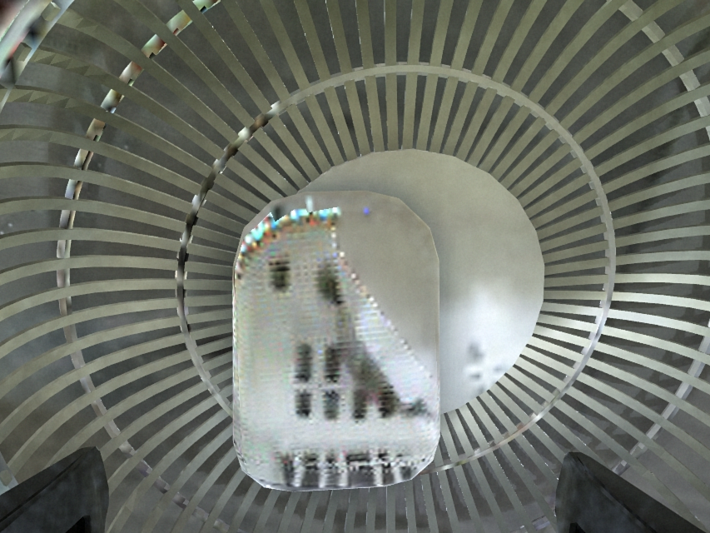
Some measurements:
1. Depth-wise, how much farther is pixel (120, 440) than pixel (231, 57)?
Approx. 25 mm
2. Depth-wise, how much farther is pixel (518, 253) than pixel (301, 217)?
Approx. 28 mm
3. Camera distance of pixel (335, 141)?
Approx. 143 mm
4. From the camera, how far is pixel (316, 147)?
Approx. 143 mm
5. how far is pixel (271, 151) from pixel (231, 57) in real life
Approx. 25 mm
